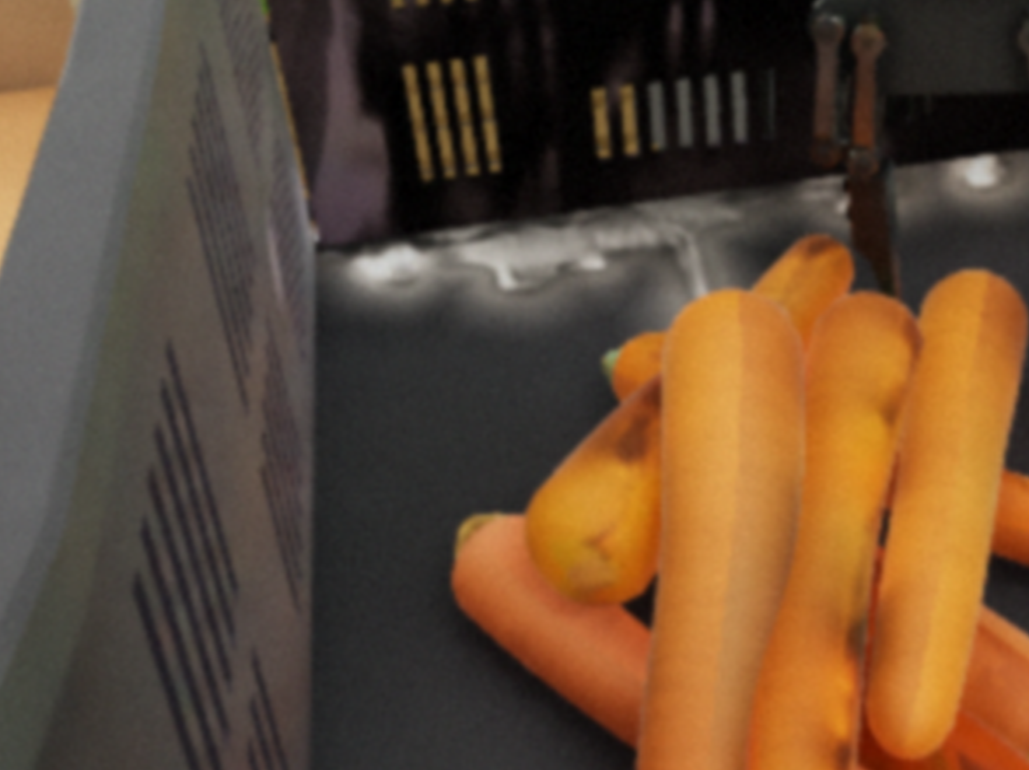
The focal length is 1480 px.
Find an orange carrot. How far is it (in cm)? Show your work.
Location: (946, 519)
Edge pixels: (892, 507), (993, 521)
Size in the image = √((993 - 892)² + (521 - 507)²) = 102 px
Real size ≈ 2.8 cm
Depth = focal length × real size / size in the image = 1480 × 2.8 / 102 = 40.6 cm
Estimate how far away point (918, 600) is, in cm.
38.1
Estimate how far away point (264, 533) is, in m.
0.399
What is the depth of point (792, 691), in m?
0.350
